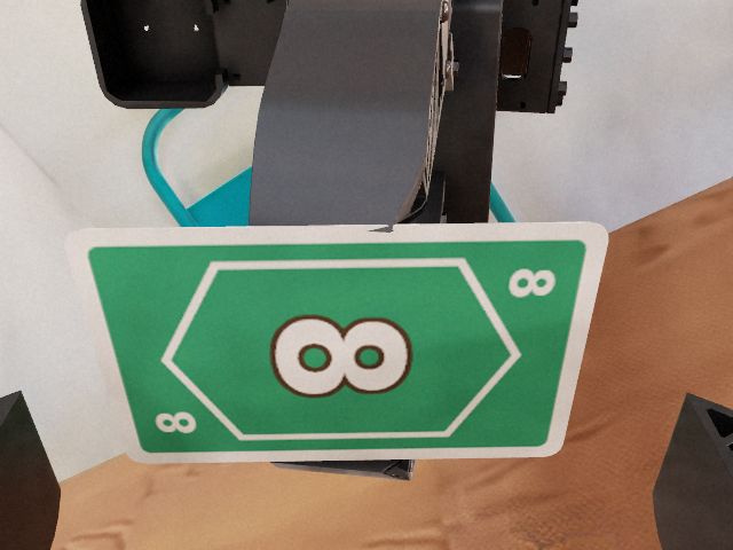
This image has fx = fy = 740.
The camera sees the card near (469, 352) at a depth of 127 millimeters.
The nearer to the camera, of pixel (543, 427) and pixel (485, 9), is pixel (543, 427).
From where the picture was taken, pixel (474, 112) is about 207 millimeters away.
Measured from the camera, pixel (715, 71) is 941 millimeters away.
